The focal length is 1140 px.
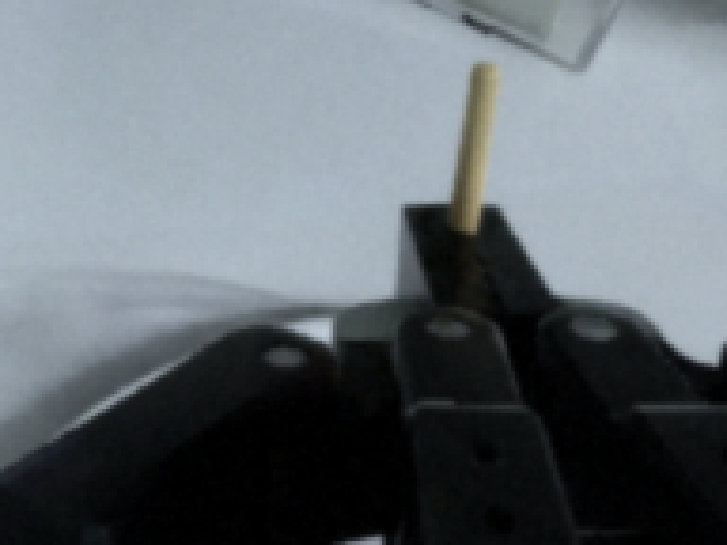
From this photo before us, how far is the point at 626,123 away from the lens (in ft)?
1.886

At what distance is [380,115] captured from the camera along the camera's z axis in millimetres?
552

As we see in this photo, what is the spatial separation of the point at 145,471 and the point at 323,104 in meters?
0.463

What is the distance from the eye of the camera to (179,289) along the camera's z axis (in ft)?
1.622

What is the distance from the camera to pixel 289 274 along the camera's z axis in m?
0.507

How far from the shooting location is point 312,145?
538mm

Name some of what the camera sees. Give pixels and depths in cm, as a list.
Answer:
- wooden stick (478, 153): 14.7 cm

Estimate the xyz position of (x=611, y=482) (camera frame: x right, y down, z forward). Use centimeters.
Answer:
(2.2, 1.9, 10.9)

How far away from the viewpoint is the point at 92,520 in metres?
0.092

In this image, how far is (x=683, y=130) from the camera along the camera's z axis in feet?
1.898

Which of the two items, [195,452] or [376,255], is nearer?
[195,452]

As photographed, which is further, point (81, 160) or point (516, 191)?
point (516, 191)

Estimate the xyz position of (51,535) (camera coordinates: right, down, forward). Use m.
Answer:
(-0.025, 0.021, 0.089)

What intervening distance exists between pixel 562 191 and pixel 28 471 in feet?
1.553

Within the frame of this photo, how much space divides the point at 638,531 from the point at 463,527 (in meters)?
0.021

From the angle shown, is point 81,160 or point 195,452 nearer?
point 195,452

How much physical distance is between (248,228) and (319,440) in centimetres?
40.2

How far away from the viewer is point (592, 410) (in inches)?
4.44
